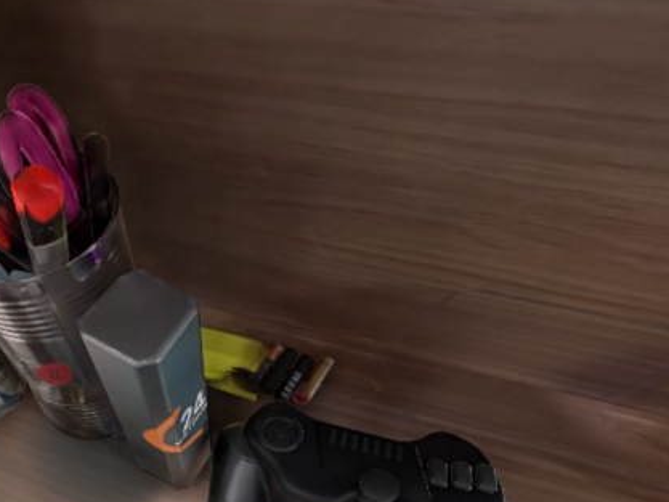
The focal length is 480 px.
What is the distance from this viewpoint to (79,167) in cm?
19.8

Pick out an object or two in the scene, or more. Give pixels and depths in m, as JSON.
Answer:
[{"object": "tall box", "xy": [148, 384], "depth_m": 0.161}]

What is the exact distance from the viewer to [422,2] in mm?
222

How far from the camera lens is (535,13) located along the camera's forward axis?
8.79 inches

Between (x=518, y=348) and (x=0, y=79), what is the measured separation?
342 mm

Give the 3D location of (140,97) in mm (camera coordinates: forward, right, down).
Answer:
(252, -105, -75)

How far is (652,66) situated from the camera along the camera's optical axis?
0.763 feet

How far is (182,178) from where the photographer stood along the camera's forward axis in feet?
0.93

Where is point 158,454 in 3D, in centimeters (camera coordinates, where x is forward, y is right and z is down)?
(21.6, -9.1, 10.4)

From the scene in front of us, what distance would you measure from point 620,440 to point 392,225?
7.92 inches

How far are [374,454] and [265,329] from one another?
0.433 ft

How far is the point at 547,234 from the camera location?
0.28 m

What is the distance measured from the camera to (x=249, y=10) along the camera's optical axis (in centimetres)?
22.5

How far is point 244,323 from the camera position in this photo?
13.92 inches
